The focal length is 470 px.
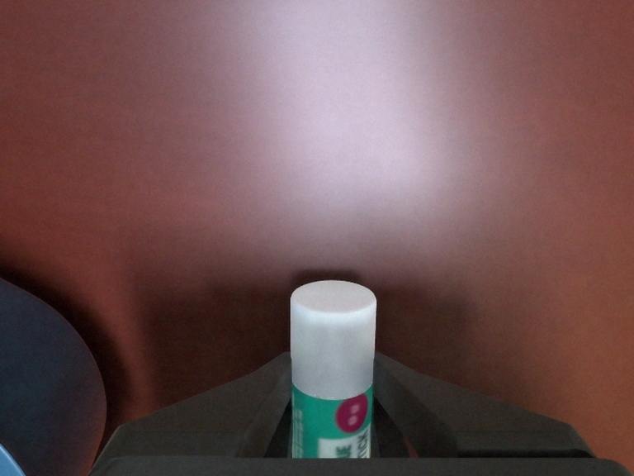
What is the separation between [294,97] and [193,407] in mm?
91

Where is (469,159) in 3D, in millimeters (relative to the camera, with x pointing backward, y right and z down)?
(-140, 45, -23)

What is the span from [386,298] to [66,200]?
0.340ft

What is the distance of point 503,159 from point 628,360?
3.31 inches

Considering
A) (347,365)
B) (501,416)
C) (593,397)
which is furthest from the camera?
(593,397)

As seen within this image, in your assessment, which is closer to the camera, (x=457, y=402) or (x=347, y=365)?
(x=457, y=402)

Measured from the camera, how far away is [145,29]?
130mm

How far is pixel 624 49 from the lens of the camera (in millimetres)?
132

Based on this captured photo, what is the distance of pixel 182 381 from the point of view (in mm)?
160

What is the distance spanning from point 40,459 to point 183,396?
59 mm

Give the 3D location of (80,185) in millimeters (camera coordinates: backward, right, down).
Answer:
(-142, -71, -16)

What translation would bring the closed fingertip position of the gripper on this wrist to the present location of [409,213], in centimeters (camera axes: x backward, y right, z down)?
(-0.4, 2.4, -4.7)

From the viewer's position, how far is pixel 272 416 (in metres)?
0.090

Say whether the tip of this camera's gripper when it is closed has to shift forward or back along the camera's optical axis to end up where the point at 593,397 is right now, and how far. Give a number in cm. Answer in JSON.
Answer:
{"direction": "forward", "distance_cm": 2.2}

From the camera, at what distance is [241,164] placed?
0.460 ft

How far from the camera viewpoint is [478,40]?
0.430 ft

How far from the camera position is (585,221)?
0.478ft

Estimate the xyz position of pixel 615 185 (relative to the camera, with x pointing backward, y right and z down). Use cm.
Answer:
(-14.3, 9.0, -1.6)

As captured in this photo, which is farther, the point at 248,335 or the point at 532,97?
the point at 248,335

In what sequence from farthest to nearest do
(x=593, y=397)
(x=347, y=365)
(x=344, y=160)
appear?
(x=593, y=397) > (x=344, y=160) > (x=347, y=365)

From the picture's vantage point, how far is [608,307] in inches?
6.05

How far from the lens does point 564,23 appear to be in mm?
130

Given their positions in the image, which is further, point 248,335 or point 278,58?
point 248,335

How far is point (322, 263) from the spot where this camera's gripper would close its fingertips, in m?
0.033

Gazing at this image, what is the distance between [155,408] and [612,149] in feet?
0.552

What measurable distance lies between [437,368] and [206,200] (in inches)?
3.72

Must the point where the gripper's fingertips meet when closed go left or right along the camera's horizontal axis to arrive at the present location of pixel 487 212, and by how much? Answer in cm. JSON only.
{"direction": "right", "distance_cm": 4.8}
